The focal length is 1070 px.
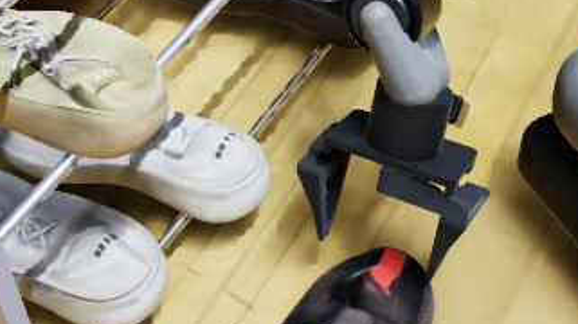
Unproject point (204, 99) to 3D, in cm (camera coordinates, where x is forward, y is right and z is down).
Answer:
(102.0, -7.9, -5.8)

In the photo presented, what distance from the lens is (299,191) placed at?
94.2 cm

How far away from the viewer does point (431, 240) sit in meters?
0.90

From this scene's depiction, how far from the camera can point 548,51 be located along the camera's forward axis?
105.8 cm

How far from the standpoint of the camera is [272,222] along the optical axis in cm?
91.9

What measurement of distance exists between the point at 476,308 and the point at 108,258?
0.29 metres

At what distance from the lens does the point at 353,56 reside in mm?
1057

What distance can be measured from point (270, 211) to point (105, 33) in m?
0.27

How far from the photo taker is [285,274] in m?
0.88

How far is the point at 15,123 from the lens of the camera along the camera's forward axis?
27.53 inches

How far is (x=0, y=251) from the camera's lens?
25.96 inches

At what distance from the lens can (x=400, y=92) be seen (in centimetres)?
73.7

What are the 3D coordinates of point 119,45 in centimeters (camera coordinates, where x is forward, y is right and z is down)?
(70.4, -10.9, -7.5)

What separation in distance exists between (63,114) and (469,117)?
44.7 centimetres

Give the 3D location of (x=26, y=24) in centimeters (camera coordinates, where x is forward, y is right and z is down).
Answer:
(72.2, -17.2, -9.0)
